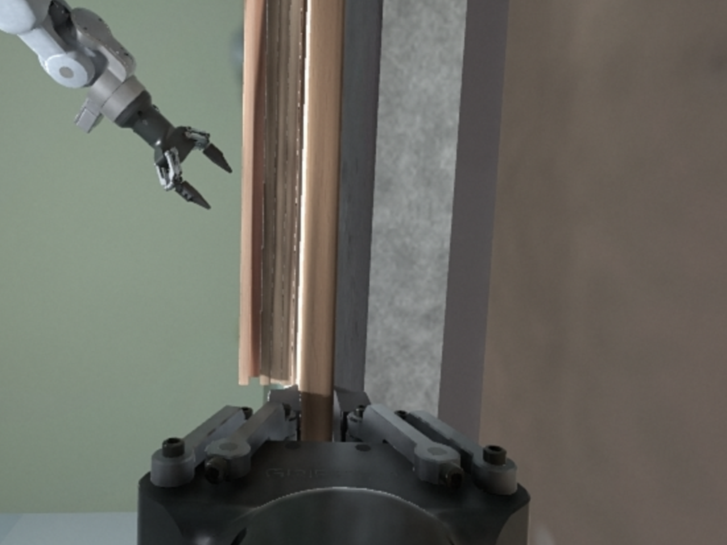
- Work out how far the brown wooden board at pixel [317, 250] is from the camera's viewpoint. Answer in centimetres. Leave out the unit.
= 19.1
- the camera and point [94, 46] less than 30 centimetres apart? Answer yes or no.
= no
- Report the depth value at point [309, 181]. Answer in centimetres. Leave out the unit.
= 18.9
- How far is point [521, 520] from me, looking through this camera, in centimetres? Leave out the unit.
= 11.5
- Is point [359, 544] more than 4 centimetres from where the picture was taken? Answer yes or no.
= yes
